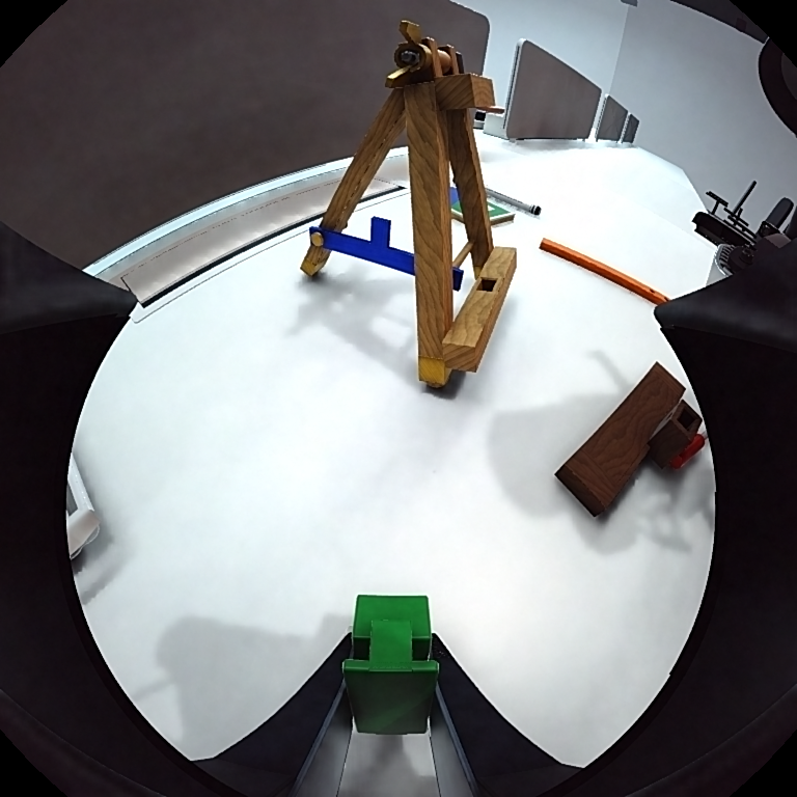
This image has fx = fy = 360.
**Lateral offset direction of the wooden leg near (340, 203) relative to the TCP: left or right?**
left

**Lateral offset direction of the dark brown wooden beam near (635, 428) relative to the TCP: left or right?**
right

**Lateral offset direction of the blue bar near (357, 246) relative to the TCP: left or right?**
left

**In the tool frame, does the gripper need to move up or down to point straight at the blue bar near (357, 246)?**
up

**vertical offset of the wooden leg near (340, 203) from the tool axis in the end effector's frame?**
193 mm up

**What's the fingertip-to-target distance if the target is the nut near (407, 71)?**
about 230 mm

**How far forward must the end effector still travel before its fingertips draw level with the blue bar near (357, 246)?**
about 154 mm

